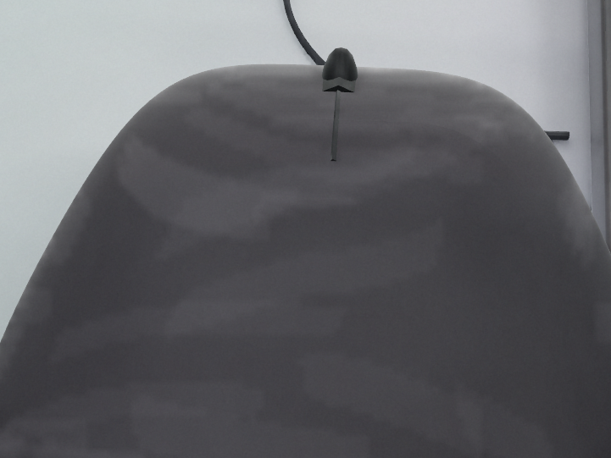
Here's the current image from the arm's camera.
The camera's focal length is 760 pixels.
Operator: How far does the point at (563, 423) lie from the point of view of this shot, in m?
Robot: 0.061 meters
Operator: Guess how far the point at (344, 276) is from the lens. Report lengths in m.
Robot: 0.066 meters
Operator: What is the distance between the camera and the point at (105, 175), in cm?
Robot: 8.9 centimeters
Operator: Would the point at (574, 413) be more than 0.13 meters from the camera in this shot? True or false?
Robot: false
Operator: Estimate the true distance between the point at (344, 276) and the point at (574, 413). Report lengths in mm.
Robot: 22 millimeters
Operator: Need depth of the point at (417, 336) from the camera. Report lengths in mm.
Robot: 62 millimeters
